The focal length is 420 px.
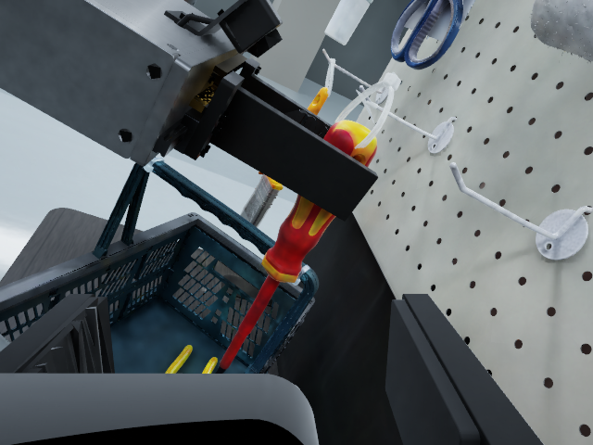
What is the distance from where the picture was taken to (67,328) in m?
0.091

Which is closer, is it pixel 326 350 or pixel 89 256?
pixel 89 256

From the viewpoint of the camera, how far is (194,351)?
564mm

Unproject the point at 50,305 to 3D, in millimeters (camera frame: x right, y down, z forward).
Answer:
(-233, 79, 399)

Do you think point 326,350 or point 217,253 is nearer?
point 326,350

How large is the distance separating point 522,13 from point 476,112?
90 millimetres

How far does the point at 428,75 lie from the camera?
1.551 feet

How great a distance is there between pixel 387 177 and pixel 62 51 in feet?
1.250

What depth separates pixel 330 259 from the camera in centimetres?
58.7

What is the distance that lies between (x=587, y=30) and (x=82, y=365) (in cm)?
23.6

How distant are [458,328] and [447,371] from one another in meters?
0.260

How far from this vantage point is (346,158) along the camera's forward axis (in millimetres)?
204

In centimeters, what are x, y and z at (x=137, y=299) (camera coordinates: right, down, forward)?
(-21.7, 10.5, 57.5)

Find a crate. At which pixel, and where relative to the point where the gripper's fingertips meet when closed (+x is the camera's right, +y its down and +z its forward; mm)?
(150,341), offset (-176, 121, 434)

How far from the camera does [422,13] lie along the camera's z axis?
35.7 cm

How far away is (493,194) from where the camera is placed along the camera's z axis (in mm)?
329

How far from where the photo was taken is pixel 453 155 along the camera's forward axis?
15.26 inches

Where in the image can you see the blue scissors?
(423,12)

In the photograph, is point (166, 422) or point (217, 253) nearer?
point (166, 422)
